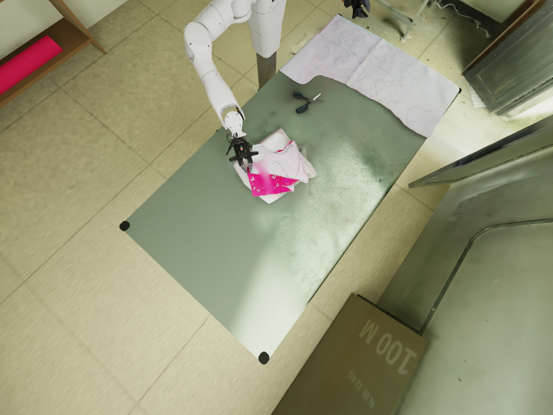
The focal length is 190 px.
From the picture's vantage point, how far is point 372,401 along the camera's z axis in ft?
3.453

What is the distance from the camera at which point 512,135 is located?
1.097 metres

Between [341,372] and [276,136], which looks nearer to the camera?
[276,136]

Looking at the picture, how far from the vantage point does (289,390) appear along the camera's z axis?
1.546 metres

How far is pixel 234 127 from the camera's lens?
82.5cm

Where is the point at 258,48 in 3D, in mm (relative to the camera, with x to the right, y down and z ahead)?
(-106, -950, 1115)

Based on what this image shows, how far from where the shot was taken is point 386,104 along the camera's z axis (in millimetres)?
1177

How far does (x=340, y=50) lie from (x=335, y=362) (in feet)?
7.301

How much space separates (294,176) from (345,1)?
105.6 centimetres

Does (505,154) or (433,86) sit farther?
(505,154)

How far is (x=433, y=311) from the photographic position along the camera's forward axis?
3.896ft

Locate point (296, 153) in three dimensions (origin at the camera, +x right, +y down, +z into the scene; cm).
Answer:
(11.0, -30.2, 103.5)

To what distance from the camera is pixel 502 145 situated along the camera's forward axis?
1.148m

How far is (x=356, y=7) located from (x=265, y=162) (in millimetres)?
1072

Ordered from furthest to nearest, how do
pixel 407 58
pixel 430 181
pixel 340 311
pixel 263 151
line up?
pixel 430 181 → pixel 340 311 → pixel 407 58 → pixel 263 151

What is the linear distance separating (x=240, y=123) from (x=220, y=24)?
1.301 feet

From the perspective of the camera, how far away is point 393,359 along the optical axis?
1.116 metres
